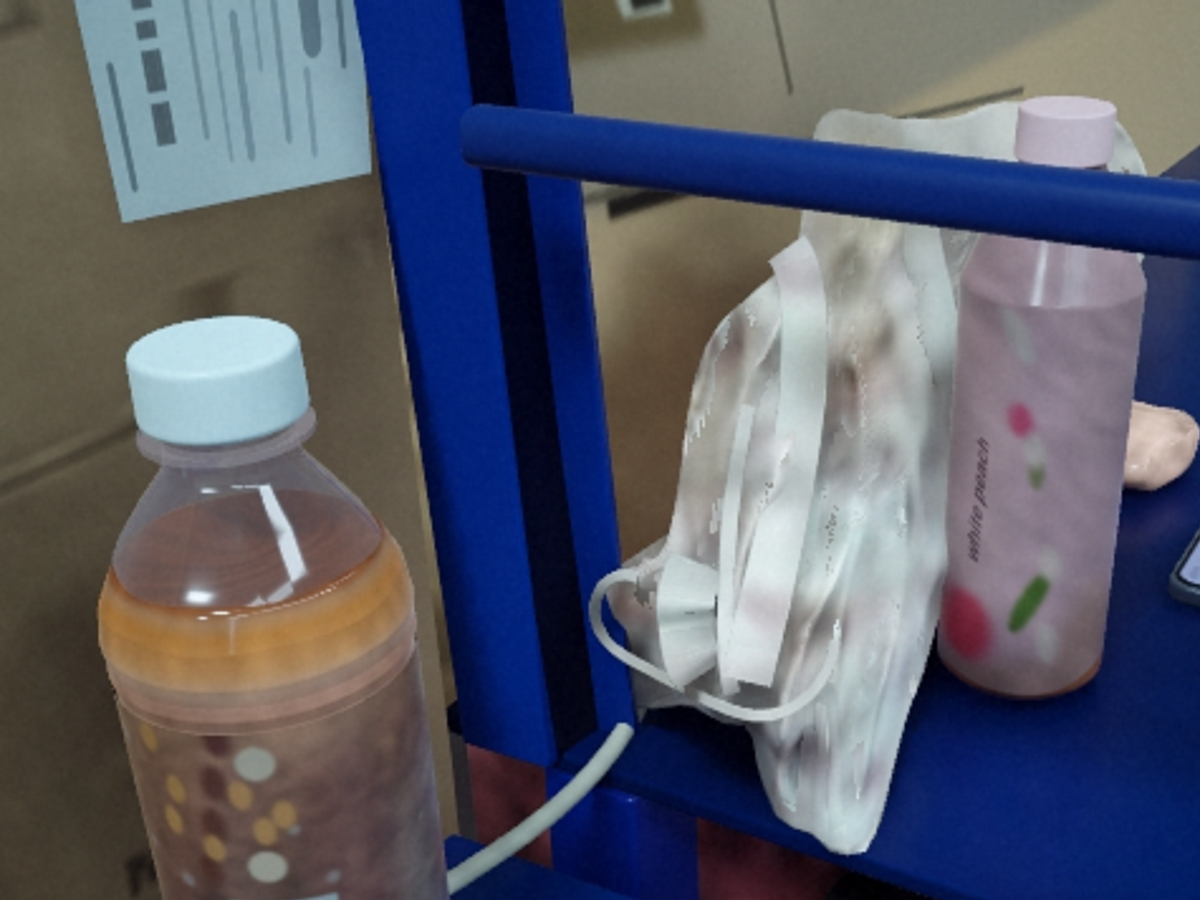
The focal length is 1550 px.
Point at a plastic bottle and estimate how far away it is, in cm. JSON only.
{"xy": [322, 721], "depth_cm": 29.7}
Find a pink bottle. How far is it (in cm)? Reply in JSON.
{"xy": [1004, 539], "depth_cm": 52.3}
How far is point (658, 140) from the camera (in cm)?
33.7
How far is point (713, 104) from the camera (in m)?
0.62
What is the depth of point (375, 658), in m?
0.30
